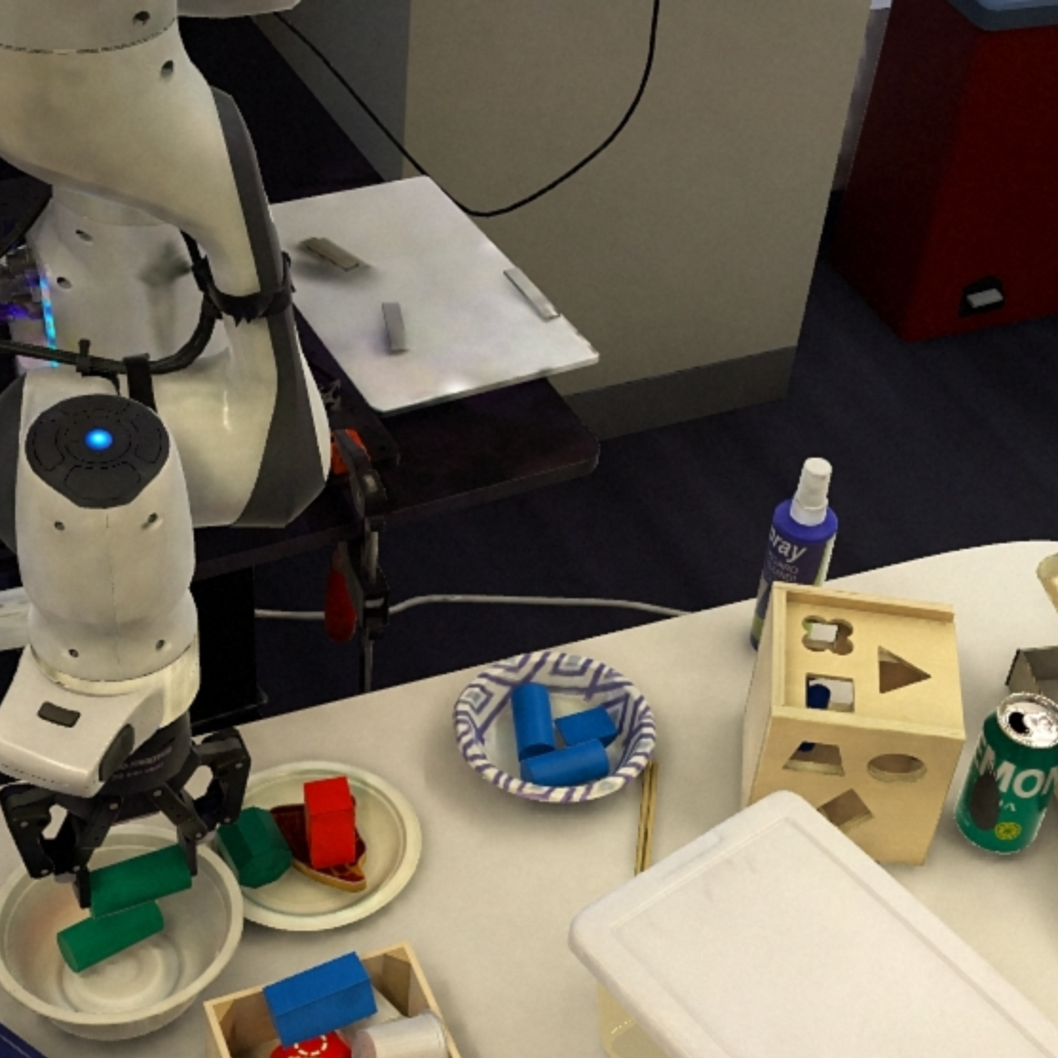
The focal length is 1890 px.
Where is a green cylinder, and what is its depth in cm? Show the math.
Location: (130, 876)
Edge pixels: (91, 896), (185, 864)
Apparent span = sqrt((185 - 91)**2 + (896 - 864)**2) = 99 px
Physical span ~ 5.8 cm
Distance = focal length * physical span / apparent span = 1890 * 5.8 / 99 = 110.7 cm
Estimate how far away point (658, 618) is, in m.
2.669
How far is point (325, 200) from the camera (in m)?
1.675
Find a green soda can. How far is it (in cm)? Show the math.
Location: (1024, 739)
Edge pixels: (984, 848), (1041, 697)
Apparent span = sqrt((1041 - 984)**2 + (848 - 697)**2) = 161 px
Physical span ~ 12.6 cm
Distance = focal length * physical span / apparent span = 1890 * 12.6 / 161 = 147.9 cm
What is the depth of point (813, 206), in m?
2.872
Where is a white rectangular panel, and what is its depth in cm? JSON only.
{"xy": [424, 270], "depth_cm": 162.0}
